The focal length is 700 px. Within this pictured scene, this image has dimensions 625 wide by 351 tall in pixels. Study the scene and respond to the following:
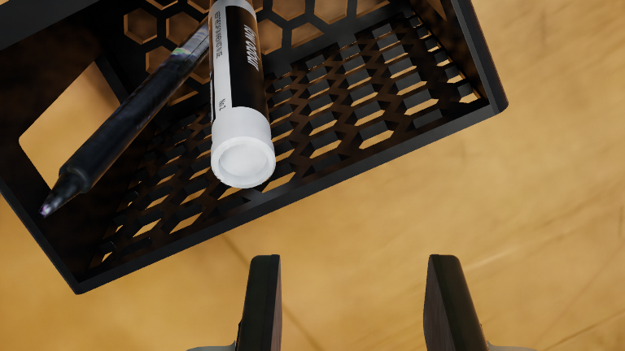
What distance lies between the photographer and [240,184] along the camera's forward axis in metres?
0.20

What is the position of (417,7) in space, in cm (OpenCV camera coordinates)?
(4.1, -6.6, 27.3)

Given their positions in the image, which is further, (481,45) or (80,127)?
(80,127)

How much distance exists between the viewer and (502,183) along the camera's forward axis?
339 millimetres

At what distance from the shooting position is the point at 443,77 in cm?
21.3

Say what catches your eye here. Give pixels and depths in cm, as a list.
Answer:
- black box [36,37]: 23.7 cm
- pen [156,93]: 24.0 cm

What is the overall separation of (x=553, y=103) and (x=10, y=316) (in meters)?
0.29

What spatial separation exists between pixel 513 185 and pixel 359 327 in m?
0.11

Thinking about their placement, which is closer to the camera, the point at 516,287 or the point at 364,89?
the point at 364,89

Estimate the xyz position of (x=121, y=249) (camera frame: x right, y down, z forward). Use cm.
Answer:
(-5.6, 2.2, 20.6)

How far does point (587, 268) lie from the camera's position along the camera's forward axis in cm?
36.1

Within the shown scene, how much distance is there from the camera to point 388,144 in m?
0.19

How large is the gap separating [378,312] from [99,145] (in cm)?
20.3

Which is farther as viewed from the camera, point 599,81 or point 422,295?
point 422,295

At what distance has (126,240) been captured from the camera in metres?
0.21

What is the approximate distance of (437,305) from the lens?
0.473ft

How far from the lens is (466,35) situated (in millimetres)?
171

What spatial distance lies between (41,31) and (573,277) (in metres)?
0.28
